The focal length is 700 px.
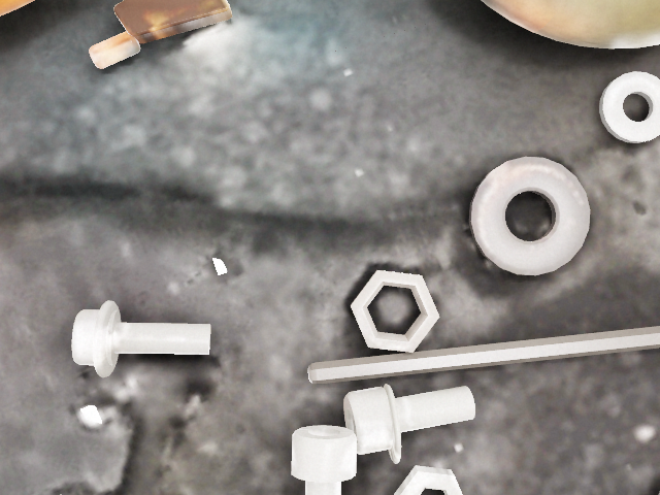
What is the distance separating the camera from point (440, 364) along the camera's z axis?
0.371 feet

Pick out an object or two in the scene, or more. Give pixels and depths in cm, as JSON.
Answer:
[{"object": "small silver bolt", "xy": [104, 347], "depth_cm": 10.7}, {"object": "allen key", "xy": [642, 336], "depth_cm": 11.3}, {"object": "hexagonal ring", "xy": [429, 316], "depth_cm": 11.3}, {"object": "small silver washer", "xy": [645, 128], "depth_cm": 11.5}, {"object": "small screw", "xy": [441, 407], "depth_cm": 11.0}]

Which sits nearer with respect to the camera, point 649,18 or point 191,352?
point 649,18

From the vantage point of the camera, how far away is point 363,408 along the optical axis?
107mm

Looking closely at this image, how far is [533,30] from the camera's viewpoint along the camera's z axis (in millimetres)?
105

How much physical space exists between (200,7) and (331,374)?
0.063 metres

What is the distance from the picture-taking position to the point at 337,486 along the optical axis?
0.102 m

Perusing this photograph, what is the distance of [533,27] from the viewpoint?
0.103 meters

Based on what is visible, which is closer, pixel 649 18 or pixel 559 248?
pixel 649 18

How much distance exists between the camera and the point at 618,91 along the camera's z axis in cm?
11.5

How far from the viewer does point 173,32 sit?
11.5 cm

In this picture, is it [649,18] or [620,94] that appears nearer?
[649,18]

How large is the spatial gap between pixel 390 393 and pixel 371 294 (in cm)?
1.6

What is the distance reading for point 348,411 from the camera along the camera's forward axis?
112mm

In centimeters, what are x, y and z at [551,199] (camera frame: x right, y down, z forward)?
(3.6, -0.8, 11.4)

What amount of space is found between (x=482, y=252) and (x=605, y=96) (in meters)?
0.033

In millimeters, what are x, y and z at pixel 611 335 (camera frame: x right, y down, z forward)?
(46, 14, 114)
